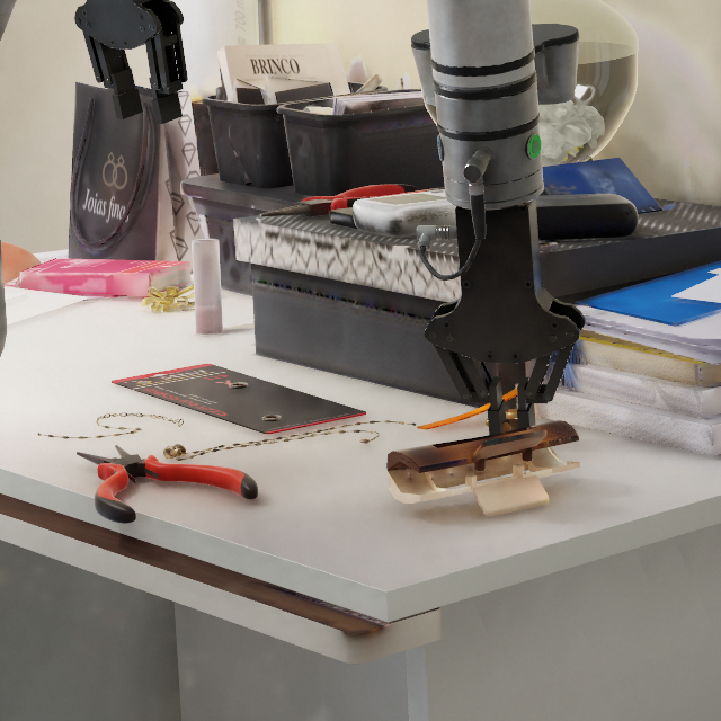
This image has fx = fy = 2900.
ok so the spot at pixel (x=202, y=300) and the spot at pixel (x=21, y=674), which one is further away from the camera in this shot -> spot at pixel (x=21, y=674)
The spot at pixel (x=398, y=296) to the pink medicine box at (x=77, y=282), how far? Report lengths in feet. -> 1.4
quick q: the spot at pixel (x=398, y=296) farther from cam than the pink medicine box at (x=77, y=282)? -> No
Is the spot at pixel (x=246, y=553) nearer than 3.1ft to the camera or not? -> No
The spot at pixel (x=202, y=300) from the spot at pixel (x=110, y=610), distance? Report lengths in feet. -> 1.5
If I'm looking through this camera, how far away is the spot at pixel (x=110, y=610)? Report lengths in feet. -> 7.9
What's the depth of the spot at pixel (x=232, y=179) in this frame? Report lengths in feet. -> 7.1
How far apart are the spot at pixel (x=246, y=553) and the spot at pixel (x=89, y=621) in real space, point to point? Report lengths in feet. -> 3.0
